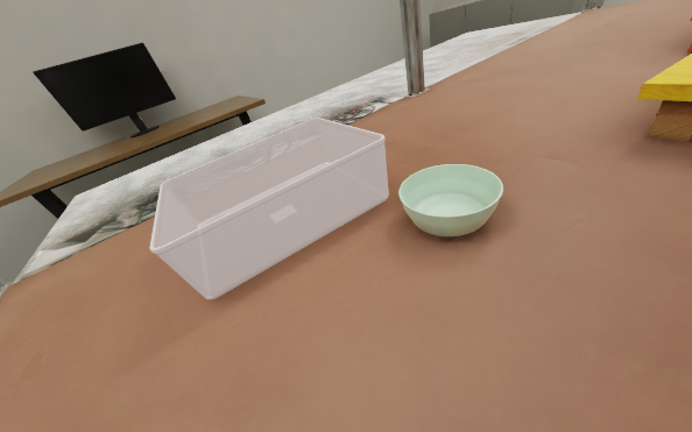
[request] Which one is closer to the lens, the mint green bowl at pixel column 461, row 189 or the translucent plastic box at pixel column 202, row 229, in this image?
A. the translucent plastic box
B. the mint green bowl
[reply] A
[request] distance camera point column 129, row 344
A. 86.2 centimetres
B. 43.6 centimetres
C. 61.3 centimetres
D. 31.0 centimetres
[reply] D
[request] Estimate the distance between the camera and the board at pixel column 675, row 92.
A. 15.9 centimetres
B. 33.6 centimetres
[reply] B
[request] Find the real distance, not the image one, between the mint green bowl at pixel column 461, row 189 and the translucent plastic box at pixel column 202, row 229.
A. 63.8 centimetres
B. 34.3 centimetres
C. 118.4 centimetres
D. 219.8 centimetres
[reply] B
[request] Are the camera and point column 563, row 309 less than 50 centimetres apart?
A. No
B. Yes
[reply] B
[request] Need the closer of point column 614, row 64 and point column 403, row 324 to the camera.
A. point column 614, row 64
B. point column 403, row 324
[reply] B
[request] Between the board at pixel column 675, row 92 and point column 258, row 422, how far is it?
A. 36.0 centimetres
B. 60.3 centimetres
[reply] B
